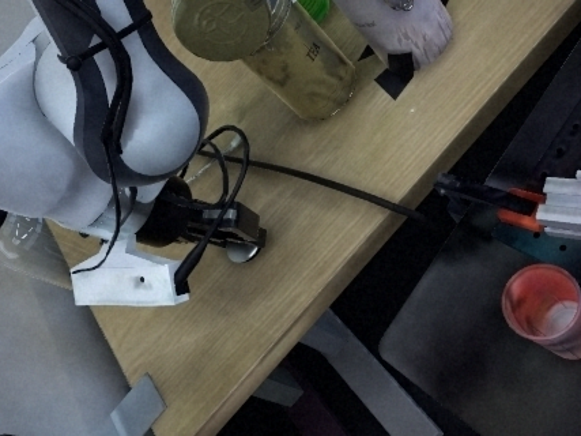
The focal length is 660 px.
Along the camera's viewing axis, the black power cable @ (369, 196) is 0.669 m out.
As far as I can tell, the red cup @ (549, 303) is 0.513 m from the camera.
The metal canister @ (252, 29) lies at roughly 0.617 m from the camera.
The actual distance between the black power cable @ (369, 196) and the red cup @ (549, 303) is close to 0.217 m.
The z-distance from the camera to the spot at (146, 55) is 0.429 m.
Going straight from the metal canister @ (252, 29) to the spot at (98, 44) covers 0.235 m.
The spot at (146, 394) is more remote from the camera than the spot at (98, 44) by 0.350 m.
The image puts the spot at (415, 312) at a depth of 0.609 m.
